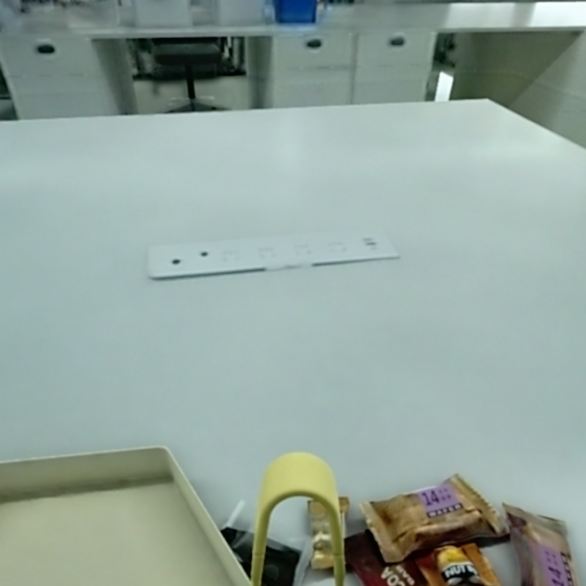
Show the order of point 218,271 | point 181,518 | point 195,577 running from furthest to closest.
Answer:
point 218,271 → point 181,518 → point 195,577

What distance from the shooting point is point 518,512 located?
11.22 inches

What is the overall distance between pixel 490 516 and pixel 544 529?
0.030m

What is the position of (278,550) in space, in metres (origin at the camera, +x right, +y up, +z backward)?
(-0.008, -0.148, -0.260)

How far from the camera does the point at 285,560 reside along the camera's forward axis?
0.837 ft

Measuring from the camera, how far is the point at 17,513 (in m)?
0.283

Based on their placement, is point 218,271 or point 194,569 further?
point 218,271

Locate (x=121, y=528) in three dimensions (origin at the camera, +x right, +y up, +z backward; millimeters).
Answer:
(-106, -146, -277)

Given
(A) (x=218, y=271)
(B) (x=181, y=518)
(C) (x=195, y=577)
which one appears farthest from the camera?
(A) (x=218, y=271)

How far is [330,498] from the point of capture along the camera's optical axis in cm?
11.0

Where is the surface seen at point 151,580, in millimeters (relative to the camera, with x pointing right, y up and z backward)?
(-80, -163, -255)

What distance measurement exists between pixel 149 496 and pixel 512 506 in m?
0.232

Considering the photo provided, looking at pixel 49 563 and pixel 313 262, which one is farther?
pixel 313 262

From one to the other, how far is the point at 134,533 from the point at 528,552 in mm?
230

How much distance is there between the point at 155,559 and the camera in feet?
0.864

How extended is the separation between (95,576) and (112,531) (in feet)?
0.083

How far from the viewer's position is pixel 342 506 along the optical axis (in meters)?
0.284

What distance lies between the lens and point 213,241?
0.560 meters

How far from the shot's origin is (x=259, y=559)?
0.115 metres

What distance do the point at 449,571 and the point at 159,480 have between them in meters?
0.186

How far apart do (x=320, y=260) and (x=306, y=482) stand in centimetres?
43.0

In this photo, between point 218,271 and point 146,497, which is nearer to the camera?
point 146,497

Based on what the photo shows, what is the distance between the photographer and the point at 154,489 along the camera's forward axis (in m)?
0.299
